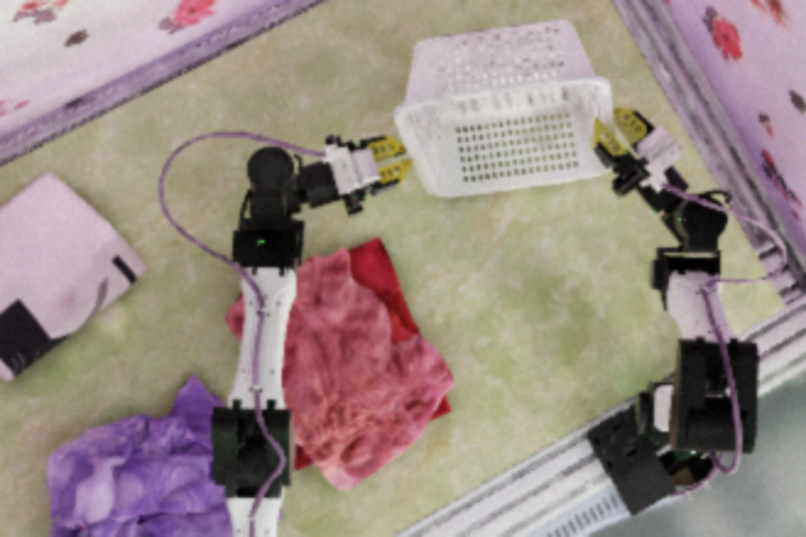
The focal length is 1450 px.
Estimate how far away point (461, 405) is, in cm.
200.0
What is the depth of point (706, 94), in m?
2.173
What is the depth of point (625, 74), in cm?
211.4
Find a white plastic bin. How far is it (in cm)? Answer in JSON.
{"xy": [478, 104], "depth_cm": 201.3}
